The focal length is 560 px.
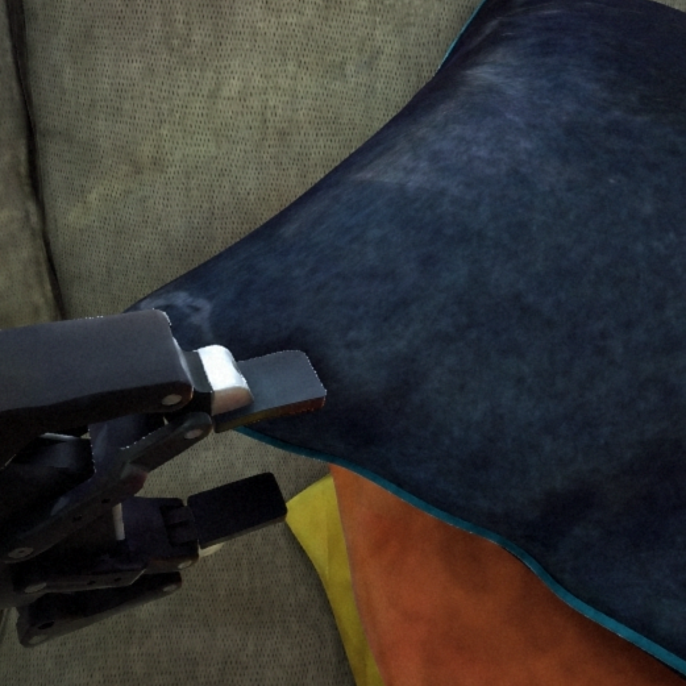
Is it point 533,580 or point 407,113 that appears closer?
point 407,113

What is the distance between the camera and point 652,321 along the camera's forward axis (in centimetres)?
17.5

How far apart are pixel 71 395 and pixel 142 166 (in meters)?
0.327

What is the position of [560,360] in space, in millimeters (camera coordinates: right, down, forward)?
(69, 5, 180)

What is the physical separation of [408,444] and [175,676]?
29.7cm

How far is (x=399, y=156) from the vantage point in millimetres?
218

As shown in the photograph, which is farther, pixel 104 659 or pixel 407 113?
pixel 104 659

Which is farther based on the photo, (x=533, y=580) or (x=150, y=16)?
(x=150, y=16)

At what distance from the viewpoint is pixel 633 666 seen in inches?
9.31

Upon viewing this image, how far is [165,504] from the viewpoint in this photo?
22.9 centimetres

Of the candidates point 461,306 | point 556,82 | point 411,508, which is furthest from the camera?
point 411,508

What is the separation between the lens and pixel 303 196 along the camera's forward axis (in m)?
0.235

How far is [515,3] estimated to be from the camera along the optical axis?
1.116 feet

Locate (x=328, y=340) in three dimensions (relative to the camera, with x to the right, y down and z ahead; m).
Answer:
(-0.005, -0.001, 0.199)

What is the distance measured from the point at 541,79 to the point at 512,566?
0.225 m

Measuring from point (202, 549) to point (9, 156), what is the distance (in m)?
0.358

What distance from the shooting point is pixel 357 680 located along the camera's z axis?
1.271ft

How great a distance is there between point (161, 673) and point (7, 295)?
307 mm

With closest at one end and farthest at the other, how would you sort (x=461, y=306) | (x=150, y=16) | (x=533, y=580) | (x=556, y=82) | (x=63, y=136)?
(x=461, y=306) < (x=556, y=82) < (x=533, y=580) < (x=150, y=16) < (x=63, y=136)

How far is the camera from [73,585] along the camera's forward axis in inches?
7.39

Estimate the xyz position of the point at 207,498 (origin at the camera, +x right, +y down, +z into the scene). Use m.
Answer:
(-0.056, 0.064, 0.235)

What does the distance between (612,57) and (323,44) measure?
0.700 feet

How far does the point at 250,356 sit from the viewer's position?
205 millimetres
